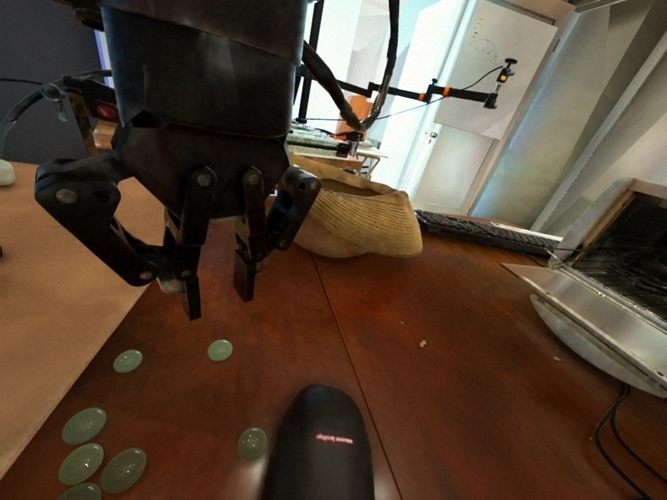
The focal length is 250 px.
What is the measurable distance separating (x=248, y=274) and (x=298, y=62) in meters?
0.129

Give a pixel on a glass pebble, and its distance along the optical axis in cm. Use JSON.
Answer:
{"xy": [215, 354], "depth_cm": 20.1}

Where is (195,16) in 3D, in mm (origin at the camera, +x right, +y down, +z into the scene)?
(-43, -72, 77)

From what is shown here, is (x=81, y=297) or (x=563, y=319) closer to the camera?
(x=81, y=297)

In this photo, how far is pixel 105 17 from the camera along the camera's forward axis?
0.278 feet

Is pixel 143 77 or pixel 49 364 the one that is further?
pixel 49 364

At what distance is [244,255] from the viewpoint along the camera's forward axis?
0.588 feet

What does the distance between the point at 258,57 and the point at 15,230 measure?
380mm

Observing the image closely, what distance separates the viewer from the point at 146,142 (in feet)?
0.338

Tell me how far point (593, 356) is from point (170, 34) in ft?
1.499

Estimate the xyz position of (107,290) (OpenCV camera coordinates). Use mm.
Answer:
(-215, 38, 239)

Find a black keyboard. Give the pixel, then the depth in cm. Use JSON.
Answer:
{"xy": [488, 239], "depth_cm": 55.4}

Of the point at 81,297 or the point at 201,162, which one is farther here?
the point at 81,297

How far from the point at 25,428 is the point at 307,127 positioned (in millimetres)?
879

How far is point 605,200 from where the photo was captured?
41.3cm

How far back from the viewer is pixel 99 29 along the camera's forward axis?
136mm

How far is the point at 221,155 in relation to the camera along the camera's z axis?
0.124m

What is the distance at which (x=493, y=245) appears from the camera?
558mm

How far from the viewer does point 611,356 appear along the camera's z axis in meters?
0.283

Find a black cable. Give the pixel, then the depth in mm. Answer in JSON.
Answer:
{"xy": [611, 416], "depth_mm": 235}
